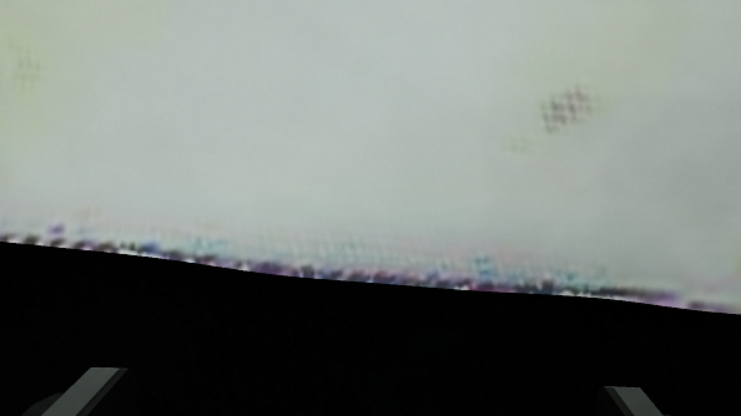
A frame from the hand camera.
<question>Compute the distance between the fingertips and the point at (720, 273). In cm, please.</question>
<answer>8.2 cm</answer>
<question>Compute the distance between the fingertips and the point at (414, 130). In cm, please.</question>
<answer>5.9 cm</answer>
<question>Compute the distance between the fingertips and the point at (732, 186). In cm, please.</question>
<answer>9.1 cm</answer>
